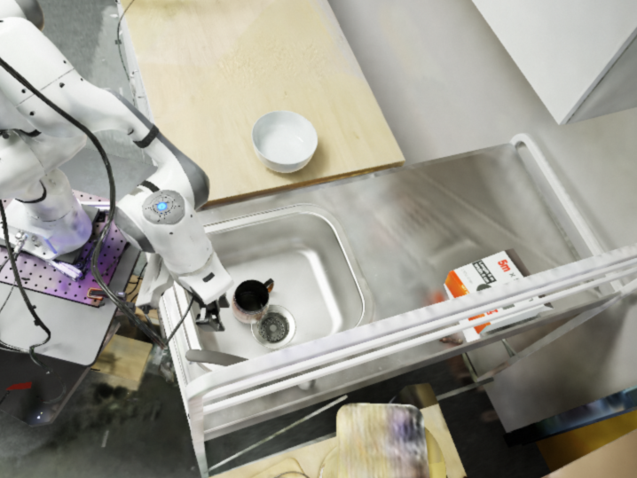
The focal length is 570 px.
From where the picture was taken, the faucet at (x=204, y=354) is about 3.8 feet away.
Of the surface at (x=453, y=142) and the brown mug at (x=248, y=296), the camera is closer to the brown mug at (x=248, y=296).
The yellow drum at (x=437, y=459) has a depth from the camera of 3.2 feet.
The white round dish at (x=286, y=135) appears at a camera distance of 5.2 feet.
